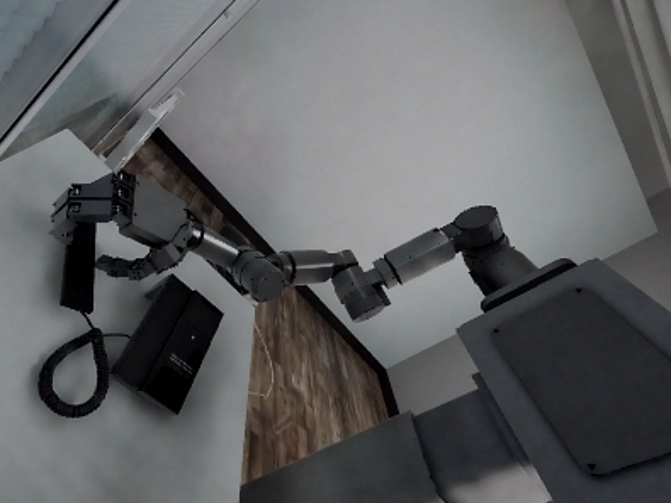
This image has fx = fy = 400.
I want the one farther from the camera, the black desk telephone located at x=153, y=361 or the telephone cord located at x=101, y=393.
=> The black desk telephone.
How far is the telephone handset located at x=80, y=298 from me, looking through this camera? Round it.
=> ~0.50 meters.
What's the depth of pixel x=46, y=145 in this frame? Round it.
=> ~0.66 meters.
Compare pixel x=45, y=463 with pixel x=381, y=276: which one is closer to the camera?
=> Pixel x=45, y=463.
